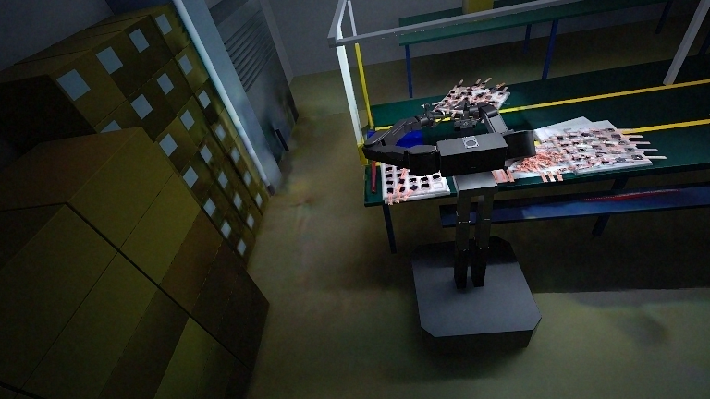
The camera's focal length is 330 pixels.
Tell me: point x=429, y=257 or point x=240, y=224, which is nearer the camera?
Point x=429, y=257.
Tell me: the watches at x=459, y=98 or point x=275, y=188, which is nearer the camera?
The watches at x=459, y=98.
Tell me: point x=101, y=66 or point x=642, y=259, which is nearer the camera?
Point x=101, y=66.
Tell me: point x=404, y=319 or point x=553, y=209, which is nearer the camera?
Point x=553, y=209.
